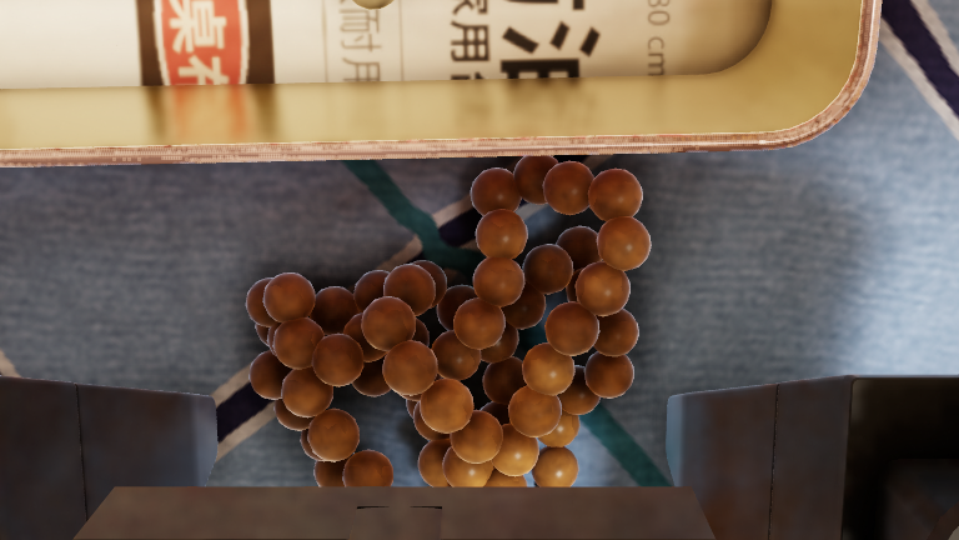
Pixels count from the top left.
1. Is pixel (799, 315) further left than the gripper is? Yes or no?
No.
2. To get the tool pointing straight at pixel (242, 374), which way do I go and by how much? Roughly is fine.
3 centimetres to the left; 1 centimetre up.
3. Determine whether the gripper is lined up with pixel (194, 353) to a tolerance of 2 centimetres. Yes or no?
No.
4. To aim the TCP right at pixel (799, 315), is that up or down in the image?
Up.
